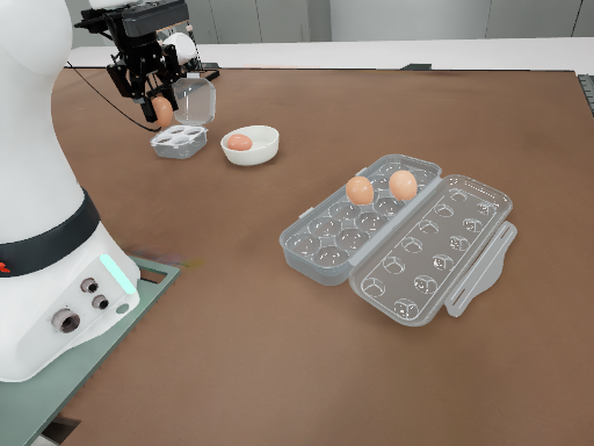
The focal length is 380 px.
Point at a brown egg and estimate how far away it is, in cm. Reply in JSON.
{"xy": [165, 105], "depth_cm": 73.3}
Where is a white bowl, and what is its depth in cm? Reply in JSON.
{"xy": [261, 135], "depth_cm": 82.8}
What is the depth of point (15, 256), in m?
0.393
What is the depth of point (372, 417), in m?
0.351
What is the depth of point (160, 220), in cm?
64.5
